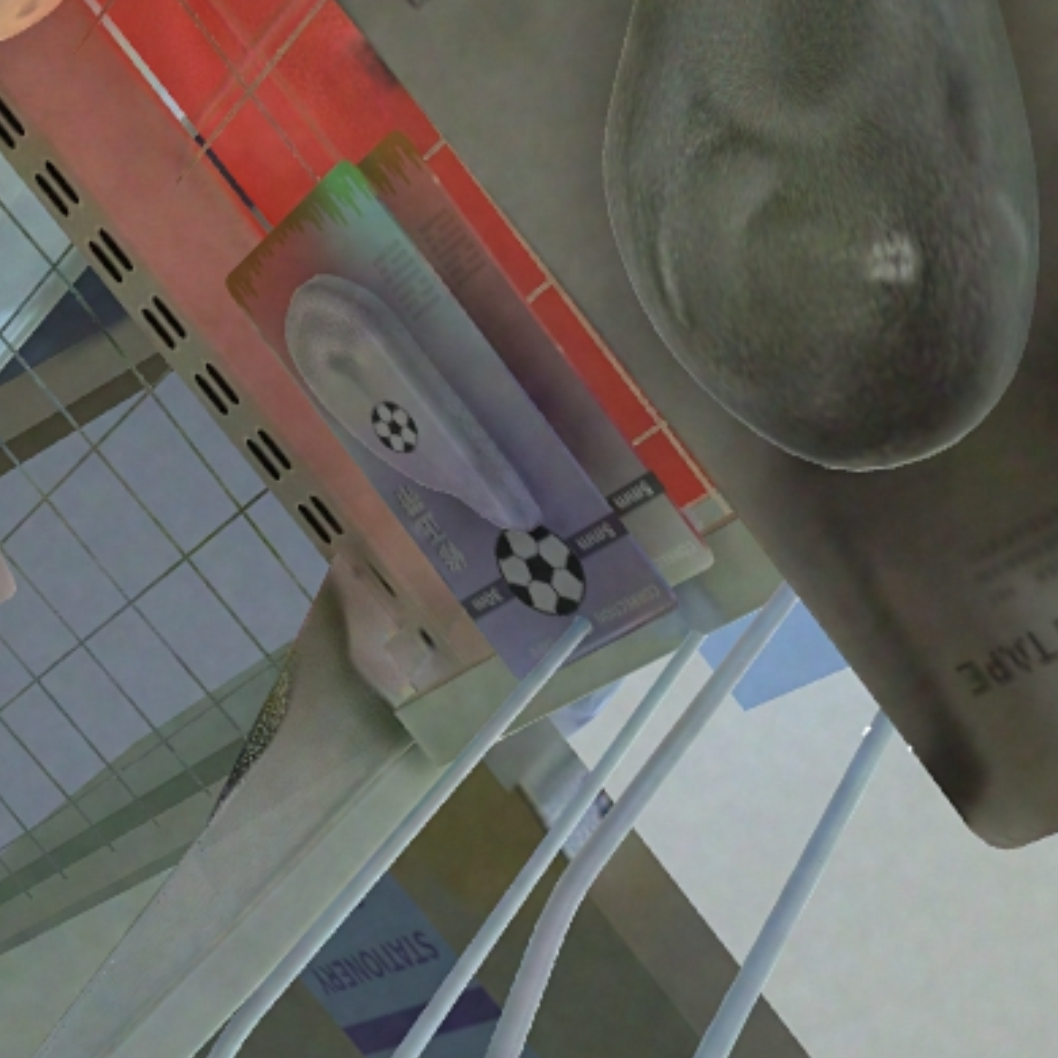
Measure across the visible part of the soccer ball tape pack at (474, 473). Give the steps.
Actual size ≈ 16.2 cm
Edge pixels: (284, 218), (604, 647)
Size in the image = √((604 − 284)² + (647 − 218)²) = 535 px
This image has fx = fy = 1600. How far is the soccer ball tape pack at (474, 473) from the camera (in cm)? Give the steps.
Depth = focal length × actual size / size in the image = 1600 × 16.2 / 535 = 48.4 cm
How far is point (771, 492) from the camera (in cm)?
22.0
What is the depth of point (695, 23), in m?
0.18
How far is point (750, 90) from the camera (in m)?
0.18
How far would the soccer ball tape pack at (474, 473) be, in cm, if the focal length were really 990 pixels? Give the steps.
Depth = focal length × actual size / size in the image = 990 × 16.2 / 535 = 30.0 cm
